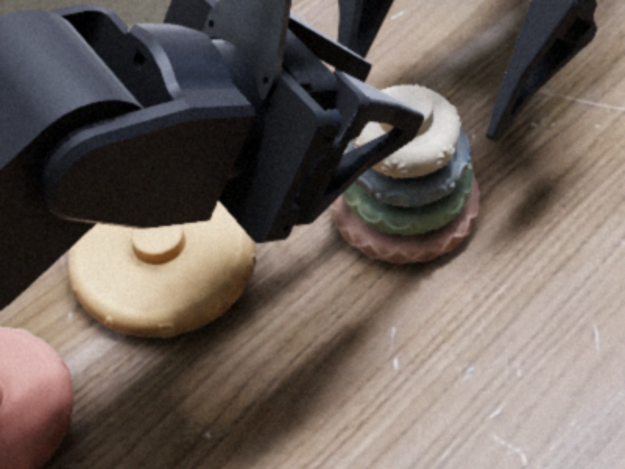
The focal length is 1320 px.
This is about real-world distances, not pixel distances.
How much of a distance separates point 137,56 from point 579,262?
0.266 m

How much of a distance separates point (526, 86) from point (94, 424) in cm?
26.0

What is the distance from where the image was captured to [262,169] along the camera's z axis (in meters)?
0.526

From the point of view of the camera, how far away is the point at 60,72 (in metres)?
0.462

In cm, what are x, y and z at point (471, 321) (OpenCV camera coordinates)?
(7.7, 4.2, 63.9)

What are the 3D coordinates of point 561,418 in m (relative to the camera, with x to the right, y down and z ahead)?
(0.115, 0.085, 0.604)

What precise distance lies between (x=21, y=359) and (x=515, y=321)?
0.772 feet

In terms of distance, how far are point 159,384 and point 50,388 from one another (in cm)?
5.1

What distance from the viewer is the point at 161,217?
50.2cm

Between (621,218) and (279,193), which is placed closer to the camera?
(279,193)

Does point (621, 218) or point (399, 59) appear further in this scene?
point (399, 59)

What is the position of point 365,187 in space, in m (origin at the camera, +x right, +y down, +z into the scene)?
(0.026, -0.023, 0.636)

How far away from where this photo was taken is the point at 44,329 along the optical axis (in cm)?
65.5

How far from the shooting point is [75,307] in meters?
0.661

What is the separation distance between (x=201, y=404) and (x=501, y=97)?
0.659ft

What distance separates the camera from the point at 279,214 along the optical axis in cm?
52.3

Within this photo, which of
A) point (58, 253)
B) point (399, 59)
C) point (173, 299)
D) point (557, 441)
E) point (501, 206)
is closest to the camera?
point (58, 253)

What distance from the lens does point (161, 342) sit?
645 millimetres

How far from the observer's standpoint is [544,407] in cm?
60.8

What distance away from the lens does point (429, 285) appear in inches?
25.71

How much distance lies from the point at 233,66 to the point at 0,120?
0.100 m

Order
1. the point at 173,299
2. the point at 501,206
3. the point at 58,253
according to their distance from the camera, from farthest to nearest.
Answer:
the point at 501,206 → the point at 173,299 → the point at 58,253

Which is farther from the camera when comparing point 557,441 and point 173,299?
point 173,299
